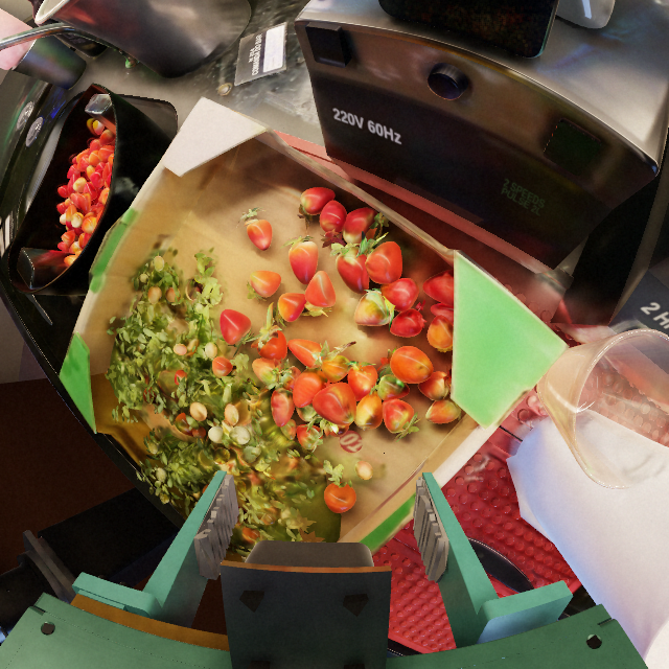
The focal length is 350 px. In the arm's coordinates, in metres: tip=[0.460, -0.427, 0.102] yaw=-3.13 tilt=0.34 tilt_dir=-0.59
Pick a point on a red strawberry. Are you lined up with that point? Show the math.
Red strawberry: at (231, 333)
Going straight down, the gripper lands at: (371, 427)
Error right in the image ≈ -0.112 m
Error up in the image ≈ 0.070 m
Image right, in the arm's axes = (cos(yaw), sin(yaw)) = (cos(-3.13), sin(-3.13)) = (-1.000, -0.012)
Image up, in the arm's axes = (-sin(yaw), cos(yaw)) = (0.012, -1.000)
Move = error right × image right + error up × image up = -0.112 × (-1.000, -0.012) + 0.070 × (0.012, -1.000) = (0.113, -0.069) m
Target = tip + move = (0.460, -0.427) + (0.113, -0.069) = (0.573, -0.496) m
Distance to move = √(0.113² + (-0.069)²) = 0.132 m
Lined up (within 0.02 m)? 0.132 ≥ 0.02, so no
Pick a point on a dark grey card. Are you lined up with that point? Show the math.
Dark grey card: at (264, 53)
Going straight down, the gripper lands at: (371, 427)
Error right in the image ≈ -0.120 m
Error up in the image ≈ 0.392 m
Image right, in the arm's axes = (cos(yaw), sin(yaw)) = (cos(-3.13), sin(-3.13)) = (-1.000, -0.012)
Image up, in the arm's axes = (-sin(yaw), cos(yaw)) = (0.012, -1.000)
Move = error right × image right + error up × image up = -0.120 × (-1.000, -0.012) + 0.392 × (0.012, -1.000) = (0.125, -0.391) m
Target = tip + move = (0.460, -0.427) + (0.125, -0.391) = (0.585, -0.818) m
Distance to move = √(0.125² + (-0.391)²) = 0.410 m
Lined up (within 0.02 m)? 0.410 ≥ 0.02, so no
